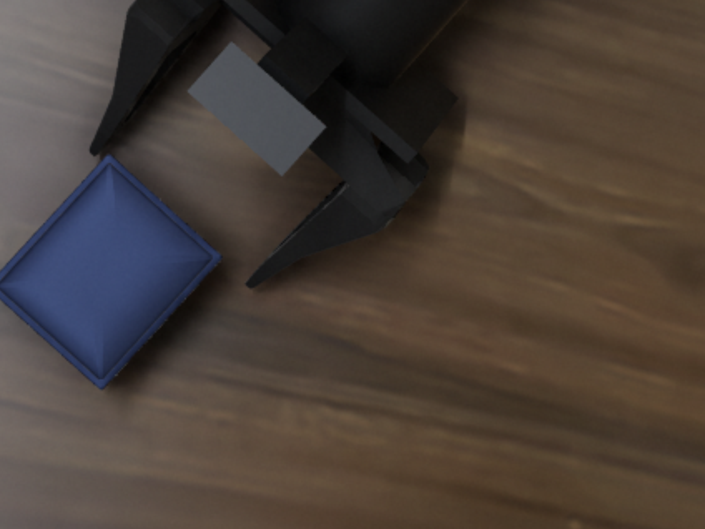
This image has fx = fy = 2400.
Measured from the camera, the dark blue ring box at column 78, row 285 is 0.879m away.
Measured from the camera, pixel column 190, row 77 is 0.940m away.
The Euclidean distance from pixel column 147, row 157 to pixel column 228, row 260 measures 0.051m.
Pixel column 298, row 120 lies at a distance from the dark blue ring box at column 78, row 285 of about 0.131m.
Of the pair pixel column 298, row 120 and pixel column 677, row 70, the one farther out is pixel column 677, row 70.
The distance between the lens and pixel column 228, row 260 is 0.940m.
